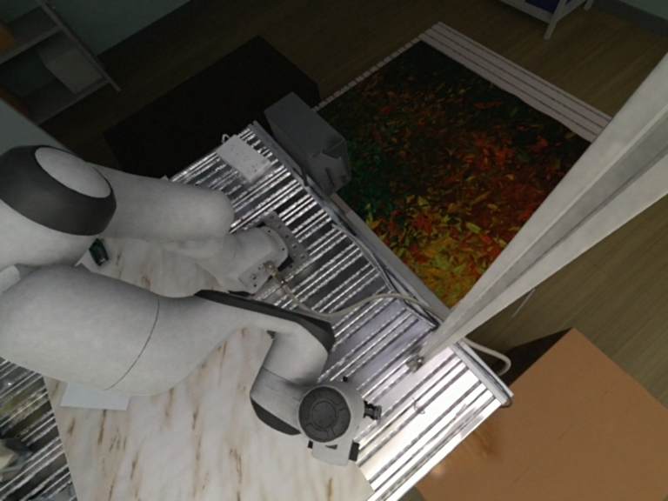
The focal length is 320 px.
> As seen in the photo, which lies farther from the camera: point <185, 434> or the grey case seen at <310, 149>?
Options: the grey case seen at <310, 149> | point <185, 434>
the grey case seen at <310, 149>
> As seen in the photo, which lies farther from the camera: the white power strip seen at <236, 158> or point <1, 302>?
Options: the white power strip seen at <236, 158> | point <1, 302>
the white power strip seen at <236, 158>
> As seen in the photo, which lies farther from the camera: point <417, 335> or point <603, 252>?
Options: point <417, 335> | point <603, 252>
point <603, 252>
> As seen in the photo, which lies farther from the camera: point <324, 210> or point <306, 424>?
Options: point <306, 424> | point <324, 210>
point <324, 210>
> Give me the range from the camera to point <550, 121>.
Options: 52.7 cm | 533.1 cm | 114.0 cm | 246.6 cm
114.0 cm
